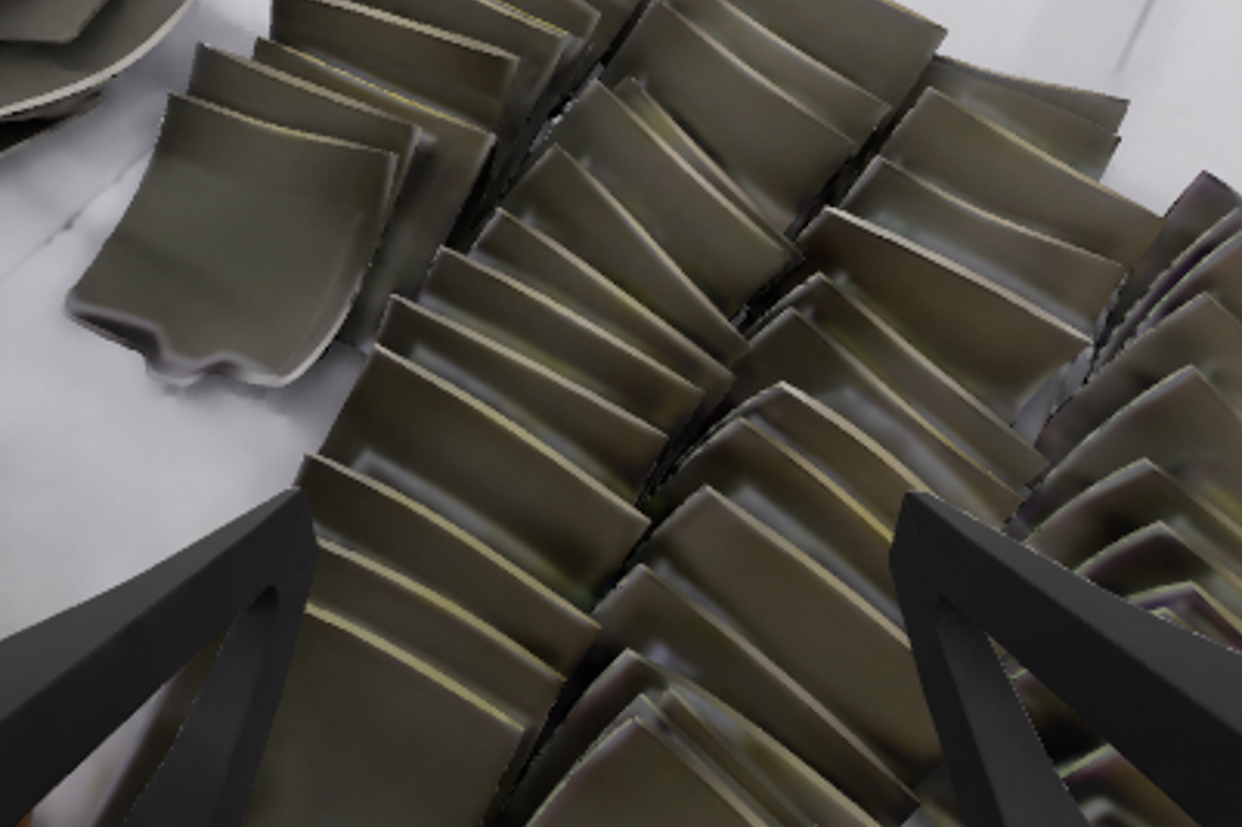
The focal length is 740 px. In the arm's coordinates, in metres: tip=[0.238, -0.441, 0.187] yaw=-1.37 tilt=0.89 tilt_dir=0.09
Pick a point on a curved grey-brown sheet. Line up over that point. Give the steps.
Curved grey-brown sheet: at (60, 69)
Where the gripper would land: (524, 585)
Gap right in the picture: about -0.239 m
Gap up in the picture: about 0.233 m
Picture right, in the arm's axes = (cos(yaw), sin(yaw)) = (cos(-1.37), sin(-1.37)) = (0.199, -0.980)
Picture up, in the arm's axes = (-sin(yaw), cos(yaw)) = (0.980, 0.199)
Move = gap right * picture right + gap up * picture up = -0.239 * (0.199, -0.980) + 0.233 * (0.980, 0.199) = (0.181, 0.281) m
New position = tip + move = (0.238, -0.441) + (0.181, 0.281) = (0.419, -0.160) m
Distance to move = sqrt(0.181^2 + 0.281^2) = 0.334 m
Lined up already (within 0.02 m)? 0.334 >= 0.02, so no
